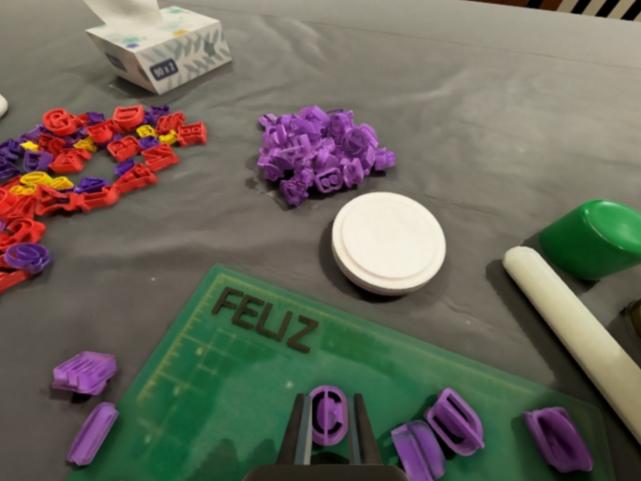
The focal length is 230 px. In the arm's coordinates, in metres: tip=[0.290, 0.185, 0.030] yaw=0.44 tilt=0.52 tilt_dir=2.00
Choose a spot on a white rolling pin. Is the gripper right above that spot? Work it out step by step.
White rolling pin: at (525, 264)
Spot straight below the gripper: (329, 406)
Gap right in the picture ≈ 0.157 m
Gap up in the picture ≈ 0.091 m
Picture right, in the arm's axes = (cos(yaw), sin(yaw)) = (cos(0.44), sin(0.44)) = (0.905, 0.426)
Picture up, in the arm's axes = (-sin(yaw), cos(yaw)) = (-0.426, 0.905)
Move = gap right * picture right + gap up * picture up = 0.157 * (0.905, 0.426) + 0.091 * (-0.426, 0.905) = (0.103, 0.149) m
Goal = tip + move = (0.290, 0.185) + (0.103, 0.149) = (0.393, 0.334) m
Length of the move = sqrt(0.103^2 + 0.149^2) = 0.181 m
Lined up (within 0.02 m)? 0.181 >= 0.02, so no
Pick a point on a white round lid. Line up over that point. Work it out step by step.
White round lid: at (363, 249)
Spot straight below the gripper: (329, 406)
Gap right in the picture ≈ 0.029 m
Gap up in the picture ≈ 0.107 m
Picture right, in the arm's axes = (cos(yaw), sin(yaw)) = (cos(0.44), sin(0.44)) = (0.905, 0.426)
Picture up, in the arm's axes = (-sin(yaw), cos(yaw)) = (-0.426, 0.905)
Move = gap right * picture right + gap up * picture up = 0.029 * (0.905, 0.426) + 0.107 * (-0.426, 0.905) = (-0.019, 0.109) m
Goal = tip + move = (0.290, 0.185) + (-0.019, 0.109) = (0.271, 0.294) m
Length of the move = sqrt((-0.019)^2 + 0.109^2) = 0.111 m
Lined up before the move (within 0.02 m)? 0.111 >= 0.02, so no
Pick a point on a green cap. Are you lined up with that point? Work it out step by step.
Green cap: at (598, 237)
Spot straight below the gripper: (329, 406)
Gap right in the picture ≈ 0.206 m
Gap up in the picture ≈ 0.106 m
Picture right, in the arm's axes = (cos(yaw), sin(yaw)) = (cos(0.44), sin(0.44)) = (0.905, 0.426)
Picture up, in the arm's axes = (-sin(yaw), cos(yaw)) = (-0.426, 0.905)
Move = gap right * picture right + gap up * picture up = 0.206 * (0.905, 0.426) + 0.106 * (-0.426, 0.905) = (0.141, 0.184) m
Goal = tip + move = (0.290, 0.185) + (0.141, 0.184) = (0.431, 0.369) m
Length of the move = sqrt(0.141^2 + 0.184^2) = 0.232 m
Lined up (within 0.02 m)? 0.232 >= 0.02, so no
